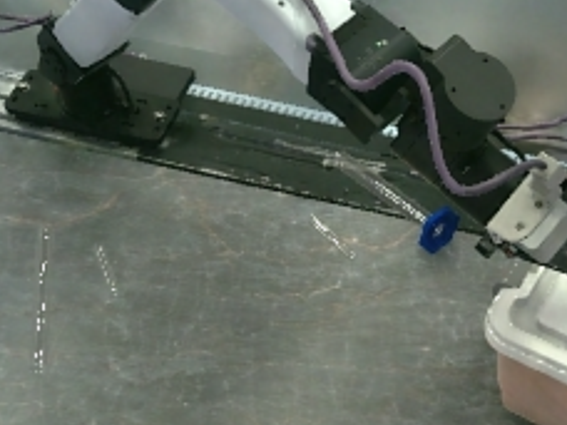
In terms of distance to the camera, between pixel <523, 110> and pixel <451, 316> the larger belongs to pixel <523, 110>.
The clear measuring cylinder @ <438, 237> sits 113.5 centimeters from the camera.
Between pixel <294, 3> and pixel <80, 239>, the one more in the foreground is pixel <294, 3>.
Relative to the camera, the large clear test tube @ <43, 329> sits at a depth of 109.8 centimeters.
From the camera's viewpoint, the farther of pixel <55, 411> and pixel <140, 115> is pixel <140, 115>.
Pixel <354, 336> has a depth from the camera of 108.0 centimeters.
